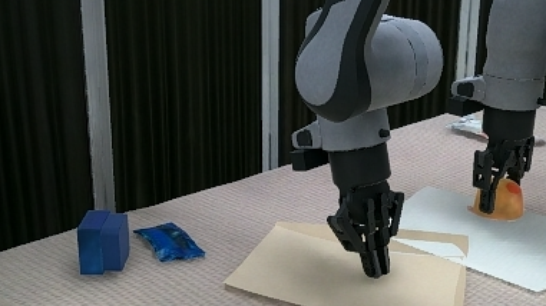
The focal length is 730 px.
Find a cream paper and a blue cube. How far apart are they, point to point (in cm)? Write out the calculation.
Cream paper: at (294, 249), depth: about 101.8 cm
Blue cube: at (111, 239), depth: about 94.1 cm
Difference in the image plane: about 24.2 cm
Depth difference = 101.8 - 94.1 = 7.7 cm
Distance = sqrt(difference in the image plane^2 + depth difference^2) = sqrt(24.2^2 + 7.7^2) = 25.4 cm
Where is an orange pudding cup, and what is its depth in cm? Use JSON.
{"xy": [503, 210], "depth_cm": 110.9}
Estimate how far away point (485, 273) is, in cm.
95.4
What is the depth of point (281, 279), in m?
0.932
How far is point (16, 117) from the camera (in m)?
1.445
